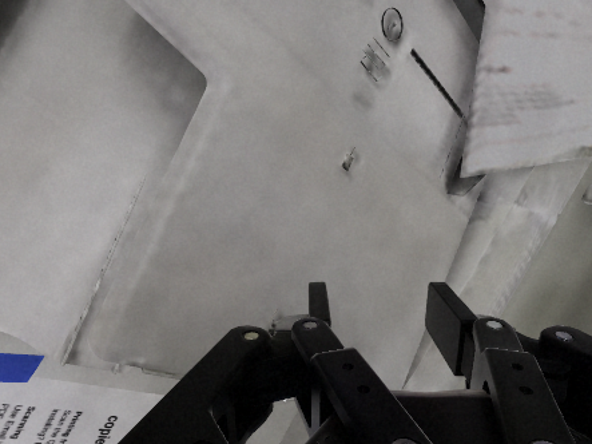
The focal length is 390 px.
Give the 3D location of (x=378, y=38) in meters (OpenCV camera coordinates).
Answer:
(0.051, -0.111, 0.240)

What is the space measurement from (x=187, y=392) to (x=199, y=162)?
0.122 meters

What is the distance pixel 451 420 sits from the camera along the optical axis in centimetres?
8.2

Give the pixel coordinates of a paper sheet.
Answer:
(571,36)

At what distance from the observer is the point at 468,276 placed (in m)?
0.311

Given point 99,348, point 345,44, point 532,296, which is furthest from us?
point 532,296

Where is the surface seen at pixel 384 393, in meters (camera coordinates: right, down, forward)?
(0.019, 0.037, 0.081)

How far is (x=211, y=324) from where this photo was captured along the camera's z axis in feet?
0.672

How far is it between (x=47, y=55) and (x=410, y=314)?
29.7 cm

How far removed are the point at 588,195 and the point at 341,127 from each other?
0.445 meters

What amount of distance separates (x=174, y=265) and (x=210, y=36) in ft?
0.355

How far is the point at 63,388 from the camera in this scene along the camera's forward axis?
312mm

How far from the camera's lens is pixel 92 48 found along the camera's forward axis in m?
0.241

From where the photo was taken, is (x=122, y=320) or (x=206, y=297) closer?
(x=122, y=320)

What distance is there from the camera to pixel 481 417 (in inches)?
3.26

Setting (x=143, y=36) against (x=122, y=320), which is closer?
(x=122, y=320)

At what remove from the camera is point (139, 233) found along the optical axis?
187 millimetres

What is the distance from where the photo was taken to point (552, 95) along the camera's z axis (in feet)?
0.953
